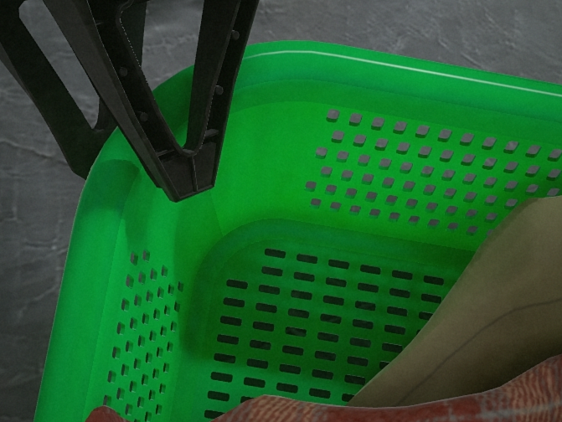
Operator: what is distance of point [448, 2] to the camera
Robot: Approx. 48.6 cm
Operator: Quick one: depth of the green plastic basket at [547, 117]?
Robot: Approx. 37.5 cm
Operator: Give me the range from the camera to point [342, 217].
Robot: Approx. 44.9 cm
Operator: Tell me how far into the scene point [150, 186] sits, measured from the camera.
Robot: Approx. 37.1 cm
